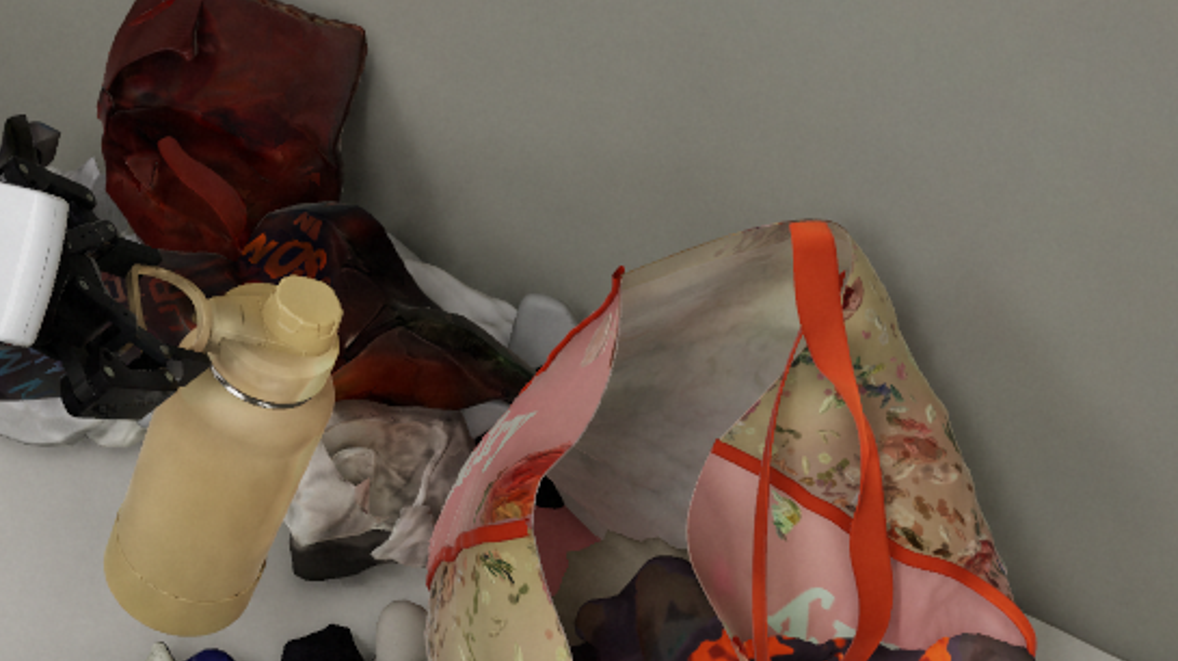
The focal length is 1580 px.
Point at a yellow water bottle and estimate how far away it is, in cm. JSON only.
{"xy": [182, 556], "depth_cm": 93.2}
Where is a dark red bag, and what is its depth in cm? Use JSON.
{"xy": [245, 124], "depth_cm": 133.6}
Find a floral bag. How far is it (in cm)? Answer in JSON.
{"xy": [766, 417], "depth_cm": 104.5}
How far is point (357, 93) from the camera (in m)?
1.366
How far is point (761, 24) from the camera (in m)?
1.098
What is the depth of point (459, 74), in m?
1.285
